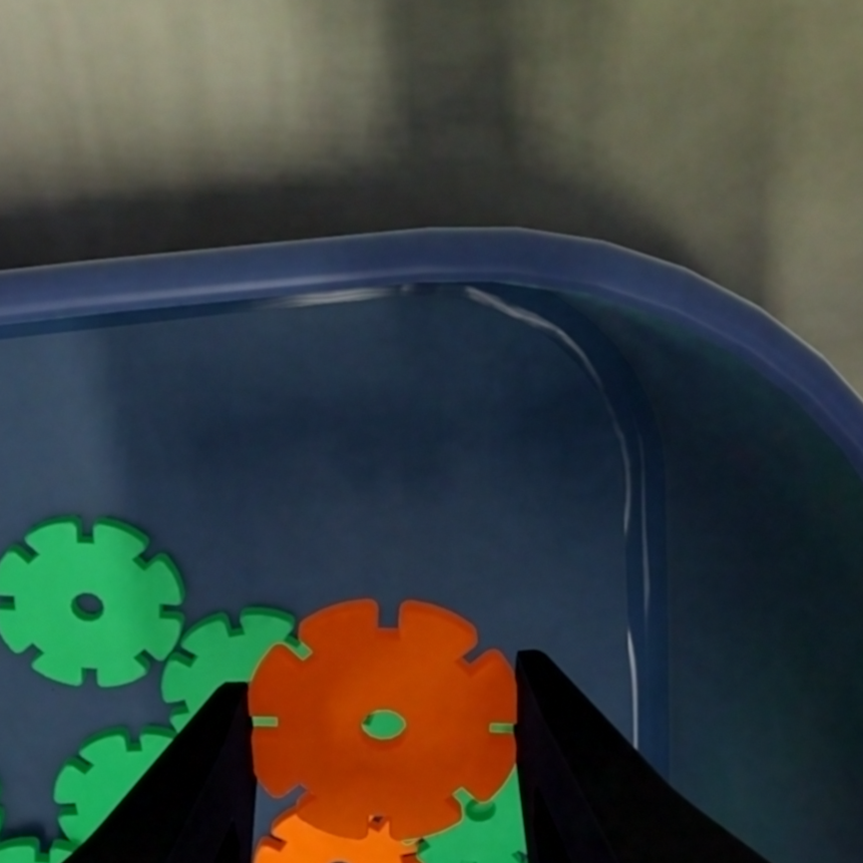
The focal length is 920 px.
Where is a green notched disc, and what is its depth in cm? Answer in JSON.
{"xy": [51, 629], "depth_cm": 16.0}
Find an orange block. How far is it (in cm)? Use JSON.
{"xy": [303, 707], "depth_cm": 10.6}
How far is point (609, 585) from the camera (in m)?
0.16
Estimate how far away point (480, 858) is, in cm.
17.4
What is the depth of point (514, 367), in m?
0.15
